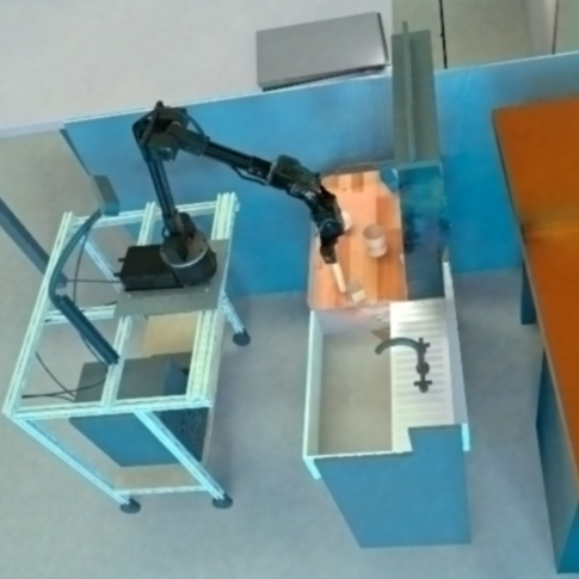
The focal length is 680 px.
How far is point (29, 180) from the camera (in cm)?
269.0
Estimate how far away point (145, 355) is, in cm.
191.9
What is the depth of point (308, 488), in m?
1.81
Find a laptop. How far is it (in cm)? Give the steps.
Location: (295, 45)
Endpoints: (256, 62), (384, 36)
Size in the image = √((384 − 256)² + (62 − 36)²) = 131 px
True size ≈ 30.8 cm
Distance = focal length × true size / size in the image = 680 × 30.8 / 131 = 159.9 cm
